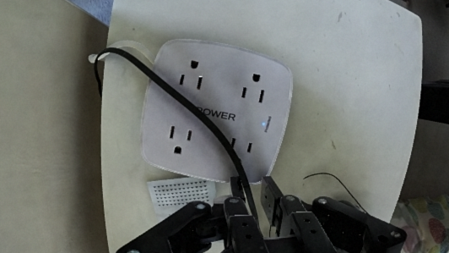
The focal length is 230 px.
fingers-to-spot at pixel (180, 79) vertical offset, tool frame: up by 7.9 centimeters
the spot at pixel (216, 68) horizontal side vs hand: left
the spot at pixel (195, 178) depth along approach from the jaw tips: 4.2 centimeters
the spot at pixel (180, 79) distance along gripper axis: 0.6 centimeters
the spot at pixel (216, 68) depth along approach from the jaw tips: 0.5 centimeters
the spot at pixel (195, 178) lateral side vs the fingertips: left
